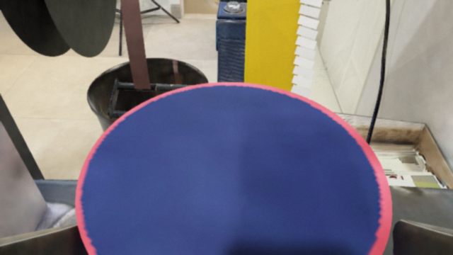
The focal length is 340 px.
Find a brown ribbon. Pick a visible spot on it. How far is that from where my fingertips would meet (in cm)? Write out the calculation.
Where the fingertips would meet: pixel (240, 240), depth ≈ 10.2 cm
Brown ribbon: pixel (141, 64), depth ≈ 71.5 cm
Ahead = object depth − fingertip depth = 71.5 − 10.2 = 61.3 cm
Right of the fingertips ≈ -18.6 cm
Down from the fingertips ≈ -16.8 cm
Total distance = √(ahead² + right² + down²) = √(61.3² + (-18.6)² + (-16.8)²) = 66.2 cm
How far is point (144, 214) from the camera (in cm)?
9.4
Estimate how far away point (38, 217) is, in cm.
15.5
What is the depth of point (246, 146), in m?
0.116
